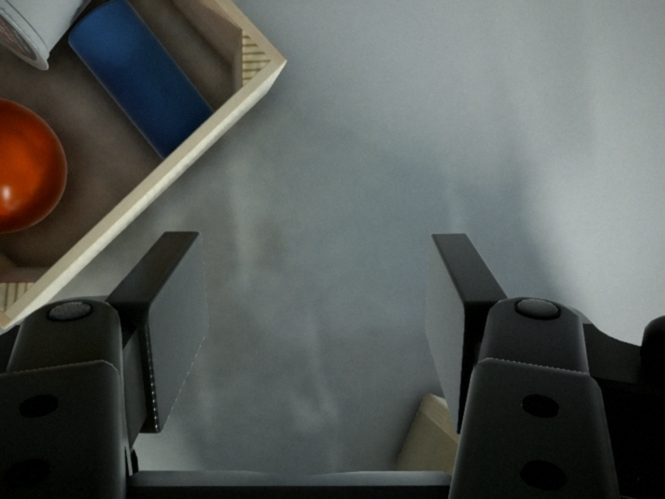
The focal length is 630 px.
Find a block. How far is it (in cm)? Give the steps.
Pixel: (114, 22)
Opposite edges: (112, 97), (168, 52)
Size in pixels = √((168 - 112)² + (97 - 52)²) = 72 px
Physical size ≈ 2.8 cm
Depth = focal length · physical size / size in pixels = 630 · 2.8 / 72 = 24.5 cm
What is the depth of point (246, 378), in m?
0.287
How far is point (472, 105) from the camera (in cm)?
30.2
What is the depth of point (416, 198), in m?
0.299
